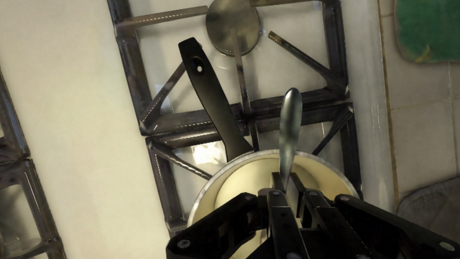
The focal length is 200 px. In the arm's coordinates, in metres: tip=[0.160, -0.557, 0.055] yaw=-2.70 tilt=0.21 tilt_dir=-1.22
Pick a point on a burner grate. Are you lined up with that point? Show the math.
Burner grate: pixel (122, 7)
Where the gripper would land: (274, 171)
Offset right in the picture ~ -0.175 m
Offset up in the picture ~ 0.178 m
Picture right, in the arm's axes = (cos(yaw), sin(yaw)) = (cos(-2.70), sin(-2.70)) = (-0.904, -0.427)
Picture up, in the arm's axes = (-sin(yaw), cos(yaw)) = (0.427, -0.904)
Move = offset right * picture right + offset up * picture up = -0.175 * (-0.904, -0.427) + 0.178 * (0.427, -0.904) = (0.234, -0.086) m
Goal = tip + move = (0.160, -0.557) + (0.234, -0.086) = (0.394, -0.643) m
Length of the move = sqrt(0.234**2 + (-0.086)**2) = 0.249 m
Lined up (within 0.02 m)? 0.249 >= 0.02, so no
